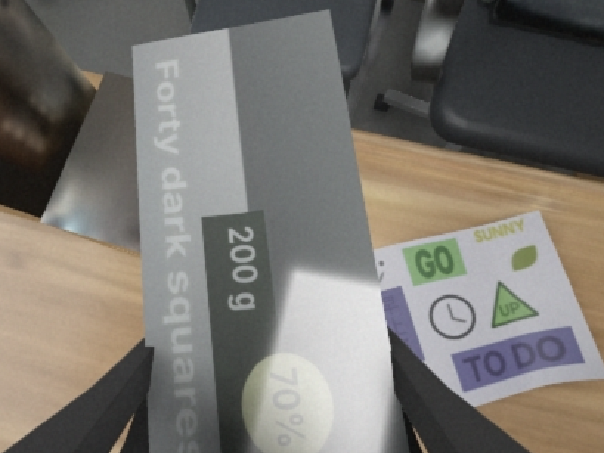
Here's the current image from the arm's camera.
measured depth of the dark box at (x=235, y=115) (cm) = 10.3
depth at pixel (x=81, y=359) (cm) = 24.5
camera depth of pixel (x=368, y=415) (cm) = 8.1
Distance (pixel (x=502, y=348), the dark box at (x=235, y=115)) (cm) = 27.9
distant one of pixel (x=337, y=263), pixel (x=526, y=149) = pixel (x=526, y=149)
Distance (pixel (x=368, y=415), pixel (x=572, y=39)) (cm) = 98.4
